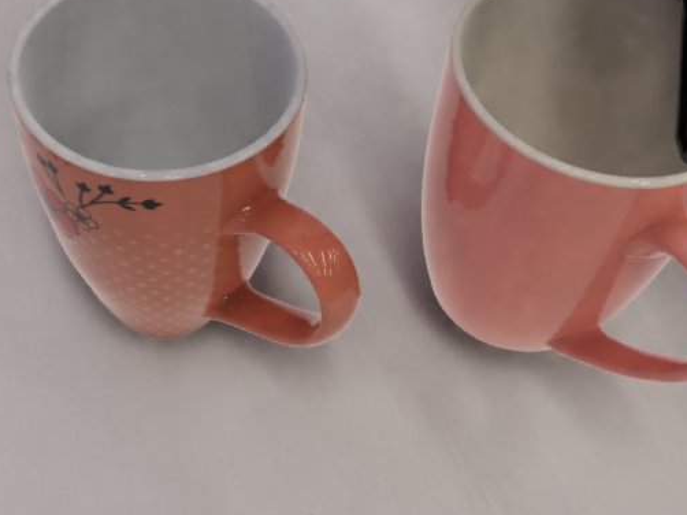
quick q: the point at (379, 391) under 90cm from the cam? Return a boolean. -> True
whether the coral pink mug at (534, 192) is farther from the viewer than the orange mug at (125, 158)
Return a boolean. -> False
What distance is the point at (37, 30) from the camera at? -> About 31.0cm.
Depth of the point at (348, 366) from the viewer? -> About 37.5cm.
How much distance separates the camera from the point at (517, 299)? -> About 32.3cm.
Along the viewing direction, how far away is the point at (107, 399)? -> About 35.8cm.
